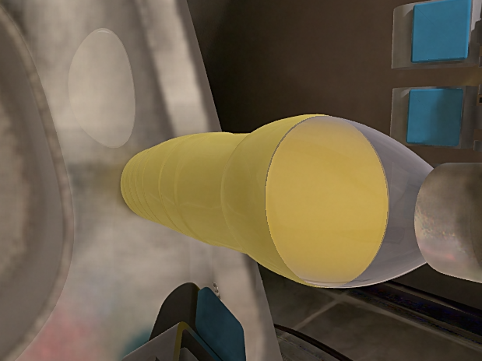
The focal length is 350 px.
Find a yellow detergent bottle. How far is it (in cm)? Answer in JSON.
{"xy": [334, 215], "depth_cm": 9.2}
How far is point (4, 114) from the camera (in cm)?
35.1
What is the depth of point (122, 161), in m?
0.27
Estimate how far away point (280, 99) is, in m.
0.37
